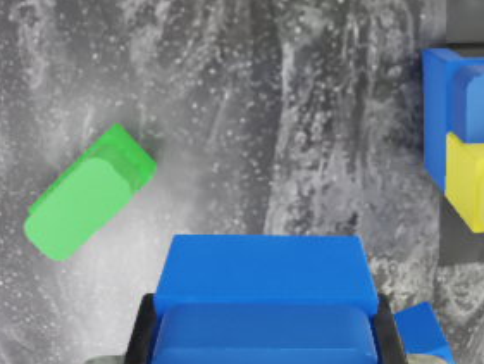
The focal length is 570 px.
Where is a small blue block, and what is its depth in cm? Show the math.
Pixel: (307, 363)
Edge pixels: (160, 330), (369, 330)
Apparent span = 369 − 160 = 209 px
Physical span ≈ 5.6 cm
Depth = focal length × physical span ÷ apparent span = 570 × 5.6 ÷ 209 = 15.3 cm
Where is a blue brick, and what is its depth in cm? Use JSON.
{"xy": [483, 88], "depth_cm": 21.4}
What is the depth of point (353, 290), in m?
0.16
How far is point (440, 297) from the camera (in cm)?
32.7
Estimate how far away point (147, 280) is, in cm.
31.9
